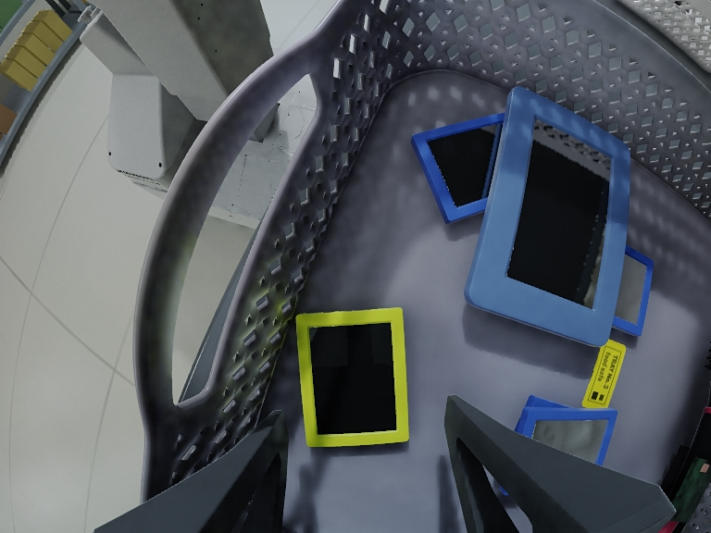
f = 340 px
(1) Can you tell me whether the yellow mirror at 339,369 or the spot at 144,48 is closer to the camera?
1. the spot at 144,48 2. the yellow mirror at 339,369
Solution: 2
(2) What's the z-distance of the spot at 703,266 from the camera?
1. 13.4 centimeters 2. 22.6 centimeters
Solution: 1
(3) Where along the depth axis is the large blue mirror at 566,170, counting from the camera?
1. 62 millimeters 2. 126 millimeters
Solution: 2
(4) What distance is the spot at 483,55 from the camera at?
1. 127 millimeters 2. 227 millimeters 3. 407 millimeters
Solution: 1
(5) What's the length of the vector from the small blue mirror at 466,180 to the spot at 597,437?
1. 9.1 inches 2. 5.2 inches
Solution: 2
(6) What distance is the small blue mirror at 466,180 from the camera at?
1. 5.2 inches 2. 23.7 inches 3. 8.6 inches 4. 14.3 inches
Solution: 1
